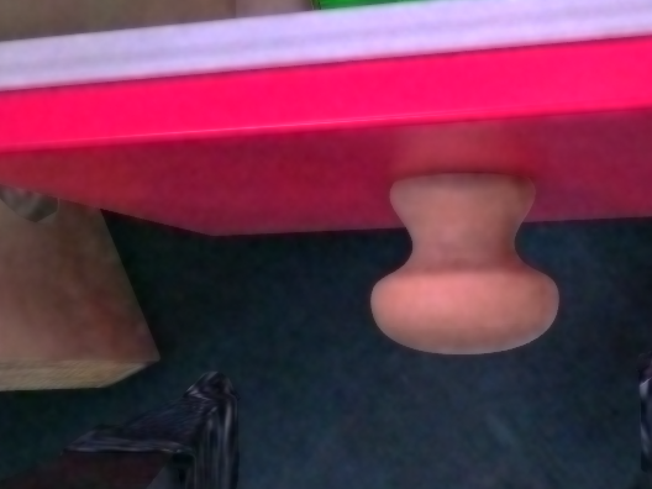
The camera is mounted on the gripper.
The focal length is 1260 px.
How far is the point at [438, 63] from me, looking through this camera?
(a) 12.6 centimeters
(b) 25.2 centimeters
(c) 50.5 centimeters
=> (a)
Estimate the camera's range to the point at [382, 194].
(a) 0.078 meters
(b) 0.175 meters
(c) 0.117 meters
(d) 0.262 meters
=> (b)
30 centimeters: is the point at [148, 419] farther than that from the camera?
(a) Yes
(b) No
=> (b)
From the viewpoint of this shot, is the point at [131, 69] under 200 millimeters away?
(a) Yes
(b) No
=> (a)
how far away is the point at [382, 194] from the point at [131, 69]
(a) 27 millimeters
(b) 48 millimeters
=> (b)
